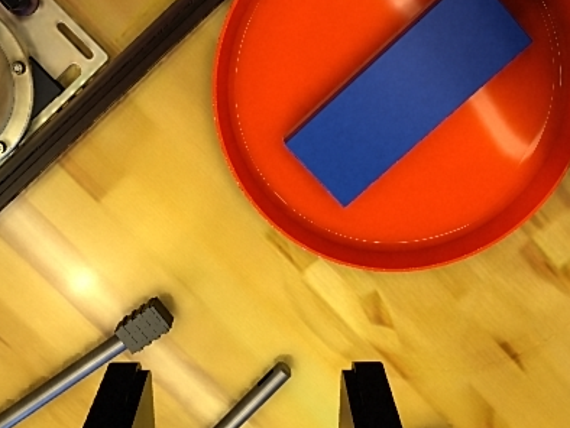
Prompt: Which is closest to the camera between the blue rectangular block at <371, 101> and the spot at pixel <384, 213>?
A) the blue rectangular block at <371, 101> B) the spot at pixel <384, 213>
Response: A) the blue rectangular block at <371, 101>

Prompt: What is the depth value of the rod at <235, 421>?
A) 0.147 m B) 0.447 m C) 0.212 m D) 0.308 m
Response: B) 0.447 m

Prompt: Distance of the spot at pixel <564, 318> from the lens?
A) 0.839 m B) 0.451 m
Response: B) 0.451 m

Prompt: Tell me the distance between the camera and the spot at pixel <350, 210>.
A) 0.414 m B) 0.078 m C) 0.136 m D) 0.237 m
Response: A) 0.414 m

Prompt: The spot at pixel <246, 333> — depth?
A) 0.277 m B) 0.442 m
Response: B) 0.442 m

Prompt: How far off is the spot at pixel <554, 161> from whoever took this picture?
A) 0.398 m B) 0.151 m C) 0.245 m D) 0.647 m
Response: A) 0.398 m

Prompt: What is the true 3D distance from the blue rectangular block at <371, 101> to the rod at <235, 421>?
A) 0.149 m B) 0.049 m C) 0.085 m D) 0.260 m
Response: D) 0.260 m

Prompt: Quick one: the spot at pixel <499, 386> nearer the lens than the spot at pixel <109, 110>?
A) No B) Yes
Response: A) No

